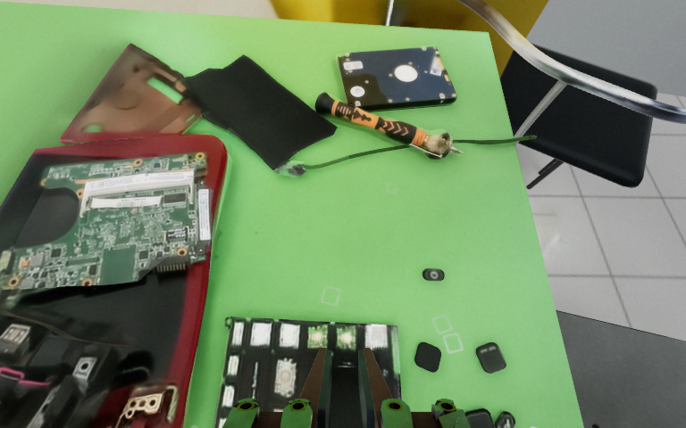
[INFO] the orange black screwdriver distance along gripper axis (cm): 5.7
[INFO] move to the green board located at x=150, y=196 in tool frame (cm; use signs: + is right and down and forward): (-13.9, -10.5, 2.8)
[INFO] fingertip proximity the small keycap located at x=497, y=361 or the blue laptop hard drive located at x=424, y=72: small keycap
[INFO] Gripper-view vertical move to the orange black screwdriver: up
